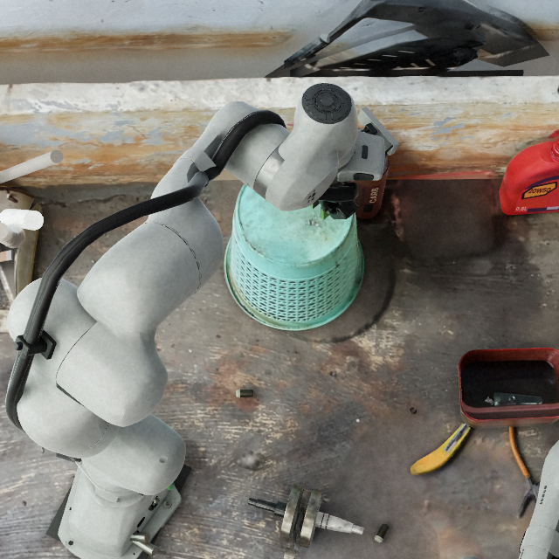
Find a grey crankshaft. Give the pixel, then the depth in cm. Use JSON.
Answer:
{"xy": [310, 500], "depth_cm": 219.4}

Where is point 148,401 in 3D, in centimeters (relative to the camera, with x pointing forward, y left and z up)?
(164.6, 15.8, -14.8)

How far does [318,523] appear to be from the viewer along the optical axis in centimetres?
222.0

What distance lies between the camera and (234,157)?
6.105 feet

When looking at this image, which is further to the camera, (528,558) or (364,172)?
(364,172)

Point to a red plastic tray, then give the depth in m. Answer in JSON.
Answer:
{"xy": [476, 413], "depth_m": 2.312}

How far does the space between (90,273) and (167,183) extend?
178 millimetres

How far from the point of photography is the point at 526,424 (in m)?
2.300

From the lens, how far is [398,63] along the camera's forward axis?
2.259 m

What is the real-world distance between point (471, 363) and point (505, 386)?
0.070m

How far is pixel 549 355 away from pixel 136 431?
0.776 m

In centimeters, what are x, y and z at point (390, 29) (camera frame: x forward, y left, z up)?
(224.1, -18.4, 41.3)

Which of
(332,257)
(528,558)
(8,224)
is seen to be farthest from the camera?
(332,257)

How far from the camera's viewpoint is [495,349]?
2.301m

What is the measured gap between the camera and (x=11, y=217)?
2013 millimetres

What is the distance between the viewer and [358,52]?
2.239m

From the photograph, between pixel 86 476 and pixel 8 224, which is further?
pixel 86 476

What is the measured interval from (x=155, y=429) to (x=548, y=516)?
1.945ft

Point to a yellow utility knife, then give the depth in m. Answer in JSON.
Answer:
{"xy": [429, 459], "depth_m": 2.306}

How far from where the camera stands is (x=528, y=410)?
231.3 centimetres
